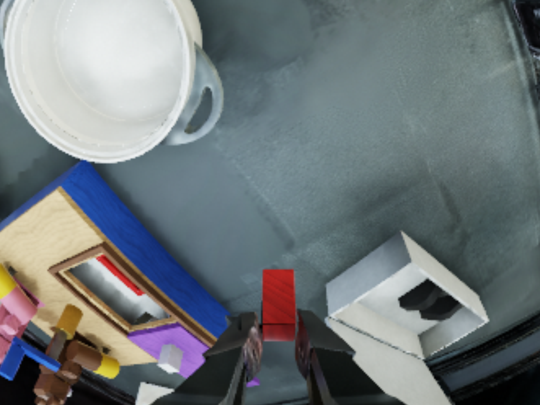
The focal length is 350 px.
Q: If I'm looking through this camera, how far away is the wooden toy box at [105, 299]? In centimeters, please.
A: Approx. 33.2 cm.
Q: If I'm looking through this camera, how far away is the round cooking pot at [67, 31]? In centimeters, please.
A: Approx. 18.4 cm.
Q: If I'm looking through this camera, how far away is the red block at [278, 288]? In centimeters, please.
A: Approx. 14.6 cm.
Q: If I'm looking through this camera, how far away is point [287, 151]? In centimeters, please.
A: Approx. 23.8 cm.
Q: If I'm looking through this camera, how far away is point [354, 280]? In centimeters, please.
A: Approx. 29.2 cm.
